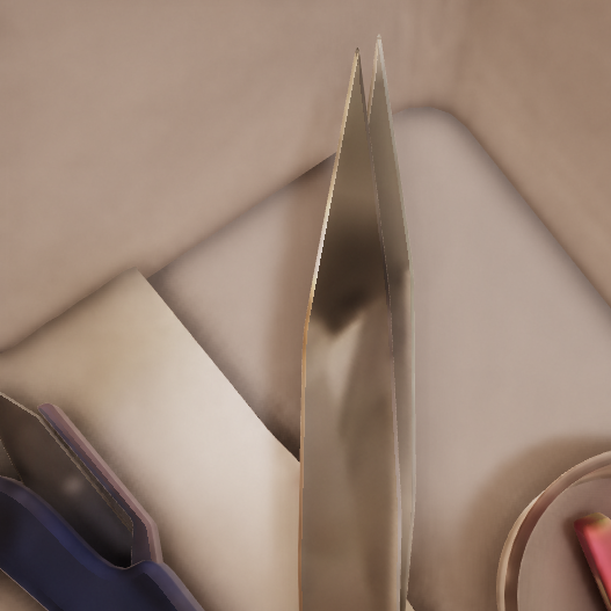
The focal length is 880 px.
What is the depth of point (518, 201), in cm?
22.3
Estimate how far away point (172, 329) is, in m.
0.21
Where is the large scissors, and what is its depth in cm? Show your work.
Position in the image: (347, 540)
Endpoints: (301, 386), (414, 389)
Size in the image = √((414 - 301)² + (389 - 386)²) = 113 px
Physical size ≈ 2.2 cm
Distance from the camera = focal length × physical size / size in the image = 880 × 2.2 / 113 = 17.1 cm
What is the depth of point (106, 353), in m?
0.21
